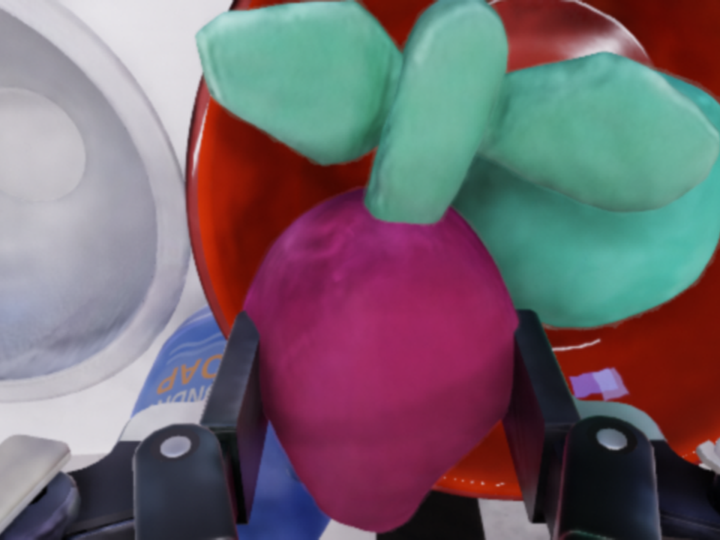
(1) What is the true 3D distance from the pink radish plushie at 419,314 to the spot at 141,209, in centimeters? Use a full sentence.
Solution: From the pink radish plushie at 419,314 to the spot at 141,209 it is 18.7 cm.
(2) What is the true 3D distance from the spot at 48,8 to the spot at 281,167, in centimeters? Use a full sentence.
Solution: From the spot at 48,8 to the spot at 281,167 it is 9.1 cm.
(3) What is the true 3D distance from the spot at 150,221 to the spot at 608,347, in centimeters? Use a full sentence.
Solution: From the spot at 150,221 to the spot at 608,347 it is 17.5 cm.
(4) What is the true 3D distance from the spot at 96,273 to the spot at 87,494, in centimeters? Use a full sentence.
Solution: From the spot at 96,273 to the spot at 87,494 it is 20.5 cm.
(5) Which object has the greater depth, the spot at 96,273 or the pink radish plushie at 419,314? Use a full sentence.
Solution: Of the spot at 96,273 and the pink radish plushie at 419,314, the one farther from the camera is the spot at 96,273.
(6) Camera distance of the spot at 150,221, in centimeters? Use a full sentence.
Solution: The picture puts the spot at 150,221 at a depth of 26.2 cm.
